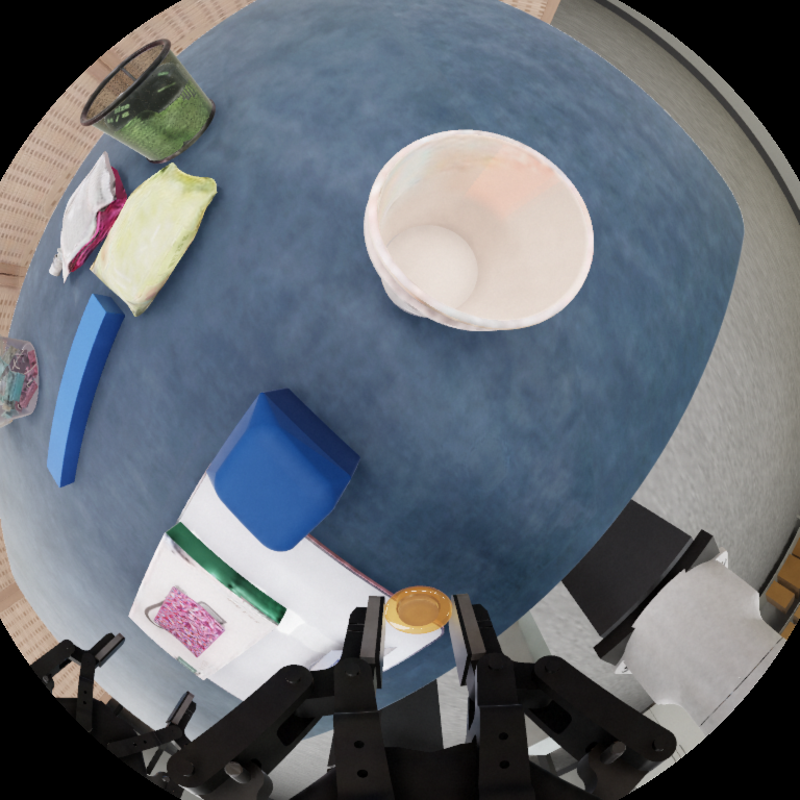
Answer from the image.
### I need the approach-axis distance from the fingertips to the white cup at (480, 213). In cm, please.
3.5 centimetres.

### If I want the jaws centered on the mesh pen holder at (185, 117) vertically in the wrist view, how far up or down do I go, in cm?
Up: 31.8 centimetres.

### The blue block at (293, 465) closer than 20 centimetres to the fingertips?
Yep.

### Is the long blue block at (74, 407) at a distance of less than 50 centimetres from the tips of the gripper fingers?
Yep.

### Using the camera on my hand, how far up or down is the white cup at (480, 213) from where I point, in cm?
Up: 18.0 centimetres.

### Lateral offset direction of the white cup at (480, 213) relative to the TCP: left or right?
Right.

### What left-right and up-down translation of the end effector aligns it with the pink card at (189, 632), leaving depth alone, in cm?
Left: 19.9 centimetres / down: 12.4 centimetres.

### Tell the distance of the fingers tips to the yellow green snack bag at (160, 244). In cm, please.
25.7 centimetres.

